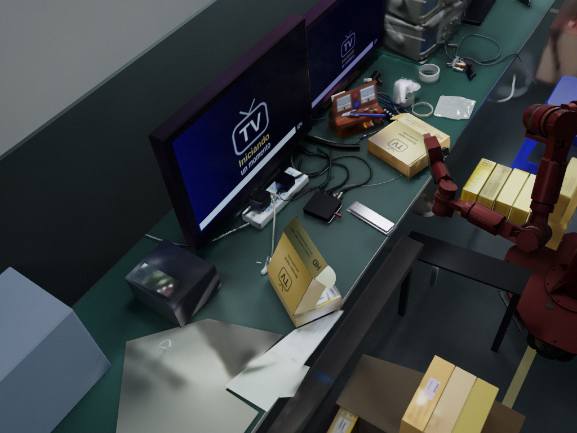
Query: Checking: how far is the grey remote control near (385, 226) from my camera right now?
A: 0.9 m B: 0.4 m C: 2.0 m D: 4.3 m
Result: C
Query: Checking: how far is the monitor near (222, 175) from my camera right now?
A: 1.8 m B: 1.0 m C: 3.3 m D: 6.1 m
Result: A
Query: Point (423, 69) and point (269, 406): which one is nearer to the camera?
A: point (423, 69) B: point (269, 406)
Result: B
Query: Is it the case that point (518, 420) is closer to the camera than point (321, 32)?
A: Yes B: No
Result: A
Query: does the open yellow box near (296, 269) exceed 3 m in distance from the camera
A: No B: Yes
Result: A
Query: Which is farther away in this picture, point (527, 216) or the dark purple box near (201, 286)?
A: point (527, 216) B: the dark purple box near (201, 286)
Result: A
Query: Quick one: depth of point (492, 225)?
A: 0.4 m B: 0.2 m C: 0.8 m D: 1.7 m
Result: D
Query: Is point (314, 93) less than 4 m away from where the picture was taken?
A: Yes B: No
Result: A
